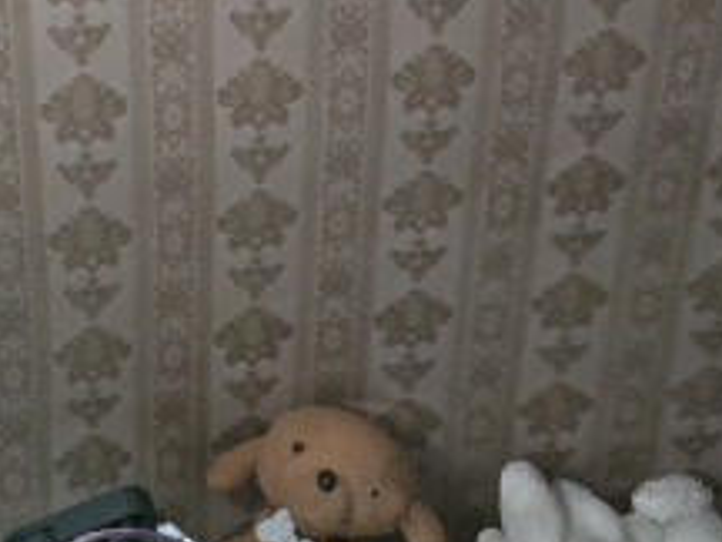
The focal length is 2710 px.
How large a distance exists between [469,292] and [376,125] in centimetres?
22.1

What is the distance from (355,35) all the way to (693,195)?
0.367 m

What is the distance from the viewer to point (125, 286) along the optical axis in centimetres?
229.0

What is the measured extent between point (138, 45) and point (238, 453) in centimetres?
44.7

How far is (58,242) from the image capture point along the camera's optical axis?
2241 mm

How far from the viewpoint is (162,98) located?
84.92 inches

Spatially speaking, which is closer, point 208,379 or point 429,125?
point 429,125

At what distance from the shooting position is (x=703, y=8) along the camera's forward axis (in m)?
2.201

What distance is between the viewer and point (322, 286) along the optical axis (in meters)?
2.333

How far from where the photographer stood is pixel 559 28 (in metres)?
2.186

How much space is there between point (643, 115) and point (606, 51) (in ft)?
0.268

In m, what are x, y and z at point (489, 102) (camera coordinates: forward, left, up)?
(2.226, -0.105, 0.138)

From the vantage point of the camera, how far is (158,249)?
7.441ft

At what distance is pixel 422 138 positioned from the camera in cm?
223.9

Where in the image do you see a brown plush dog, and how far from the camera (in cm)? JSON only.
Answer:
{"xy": [322, 506], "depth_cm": 233.6}

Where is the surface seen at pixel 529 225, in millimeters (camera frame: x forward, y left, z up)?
(2331, -144, 39)
